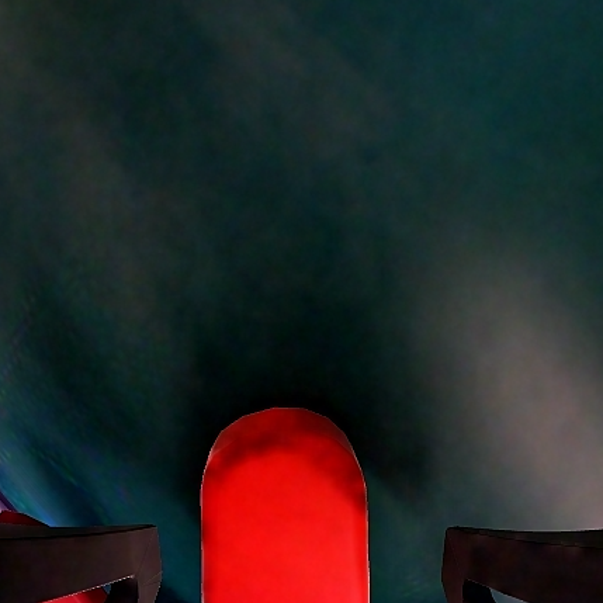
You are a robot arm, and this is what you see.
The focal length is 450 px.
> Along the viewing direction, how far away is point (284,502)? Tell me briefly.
Relative to the camera, point (284,502) sits at a depth of 8.0 centimeters.
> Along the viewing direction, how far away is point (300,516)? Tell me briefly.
Relative to the camera, point (300,516) sits at a depth of 8.0 centimeters.
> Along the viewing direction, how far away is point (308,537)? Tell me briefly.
Relative to the camera, point (308,537) sits at a depth of 8.1 centimeters.
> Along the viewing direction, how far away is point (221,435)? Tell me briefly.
Relative to the camera, point (221,435) sits at a depth of 9.0 centimeters.
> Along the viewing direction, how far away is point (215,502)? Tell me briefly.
Relative to the camera, point (215,502) sits at a depth of 7.9 centimeters.
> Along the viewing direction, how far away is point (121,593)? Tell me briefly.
Relative to the camera, point (121,593) sits at a depth of 7.2 centimeters.
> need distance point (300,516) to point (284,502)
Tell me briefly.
Taking depth into account, point (300,516) and point (284,502) are 0.4 centimeters apart.
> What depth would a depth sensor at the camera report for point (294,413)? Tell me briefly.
From the lens, point (294,413) is about 9.0 centimeters away.
